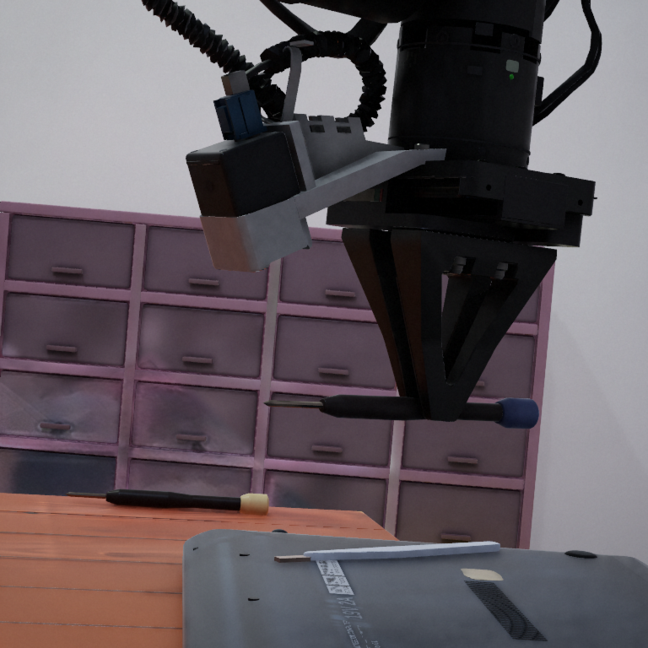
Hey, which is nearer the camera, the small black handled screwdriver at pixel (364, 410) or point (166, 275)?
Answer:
the small black handled screwdriver at pixel (364, 410)
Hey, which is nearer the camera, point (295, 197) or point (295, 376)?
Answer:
point (295, 197)
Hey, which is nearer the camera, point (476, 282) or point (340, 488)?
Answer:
point (476, 282)
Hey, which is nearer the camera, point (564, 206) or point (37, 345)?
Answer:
point (564, 206)
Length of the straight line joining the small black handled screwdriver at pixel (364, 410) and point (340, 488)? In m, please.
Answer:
1.91 meters
